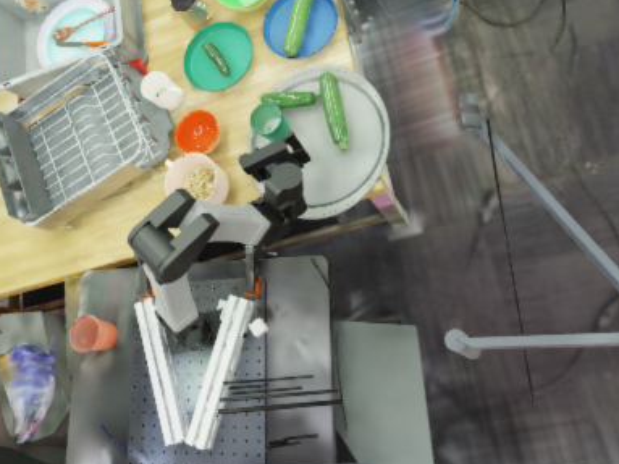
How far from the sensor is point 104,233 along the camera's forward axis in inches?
59.02

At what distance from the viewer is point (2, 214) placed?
5.275 feet

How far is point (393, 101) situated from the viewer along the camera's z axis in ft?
6.955

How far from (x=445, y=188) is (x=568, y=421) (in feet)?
2.486

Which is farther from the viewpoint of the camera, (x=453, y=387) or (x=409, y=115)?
(x=409, y=115)

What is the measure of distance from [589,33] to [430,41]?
49.7 cm

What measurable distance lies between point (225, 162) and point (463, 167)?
890mm

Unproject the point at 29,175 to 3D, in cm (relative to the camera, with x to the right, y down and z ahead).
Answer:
(-66.8, -13.5, 146.9)

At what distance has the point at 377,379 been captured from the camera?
126.7 cm

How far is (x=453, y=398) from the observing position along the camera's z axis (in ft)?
6.133

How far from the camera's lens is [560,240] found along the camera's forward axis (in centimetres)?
186.9

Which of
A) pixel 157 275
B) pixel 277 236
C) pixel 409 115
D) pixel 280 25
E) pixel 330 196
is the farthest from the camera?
pixel 409 115

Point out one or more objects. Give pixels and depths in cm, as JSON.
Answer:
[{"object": "red bowl", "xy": [202, 136], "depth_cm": 147.0}, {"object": "dish rack", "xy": [125, 125], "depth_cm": 151.5}, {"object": "blue plate", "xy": [278, 15], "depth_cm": 147.7}, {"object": "green cup", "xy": [277, 117], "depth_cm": 139.9}, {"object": "gray bin", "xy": [15, 60], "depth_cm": 165.0}, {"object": "pink bowl", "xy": [178, 173], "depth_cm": 140.5}]

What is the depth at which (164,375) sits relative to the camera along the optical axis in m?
1.268

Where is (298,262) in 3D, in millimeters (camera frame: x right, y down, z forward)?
(-24, 63, 1294)

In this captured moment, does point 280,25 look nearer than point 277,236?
No

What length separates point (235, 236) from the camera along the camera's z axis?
3.546ft

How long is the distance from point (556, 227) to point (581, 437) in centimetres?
59.0
